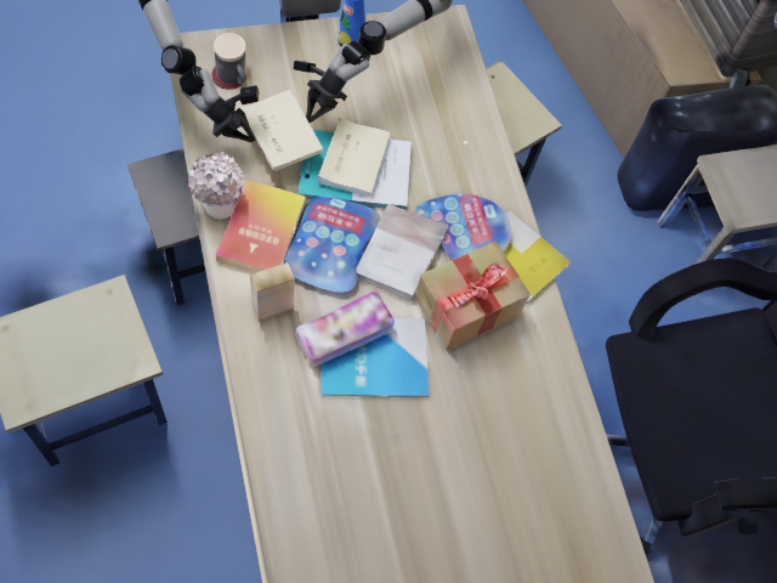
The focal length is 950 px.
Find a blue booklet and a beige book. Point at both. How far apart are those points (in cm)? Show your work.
Blue booklet: at (363, 369), depth: about 218.3 cm
Beige book: at (351, 151), depth: about 240.6 cm
Gap across the image: about 53.5 cm
Depth gap = 240.6 - 218.3 = 22.3 cm
Straight-line distance = sqrt(gap across the image^2 + depth gap^2) = sqrt(53.5^2 + 22.3^2) = 58.0 cm
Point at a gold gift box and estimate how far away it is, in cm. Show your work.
Location: (481, 296)
Edges: (425, 316), (517, 272)
Size in pixels = sqrt((517 - 425)^2 + (316 - 272)^2) = 102 px
True size: about 23.9 cm
Distance = focal length * true size / size in pixels = 950 * 23.9 / 102 = 222.6 cm
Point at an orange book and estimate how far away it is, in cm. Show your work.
Location: (267, 222)
Edges: (230, 217), (291, 239)
Size in pixels = sqrt((291 - 230)^2 + (239 - 217)^2) = 65 px
True size: about 15.6 cm
Distance = focal length * true size / size in pixels = 950 * 15.6 / 65 = 228.0 cm
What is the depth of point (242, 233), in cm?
228.3
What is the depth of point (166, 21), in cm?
223.2
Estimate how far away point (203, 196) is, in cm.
221.3
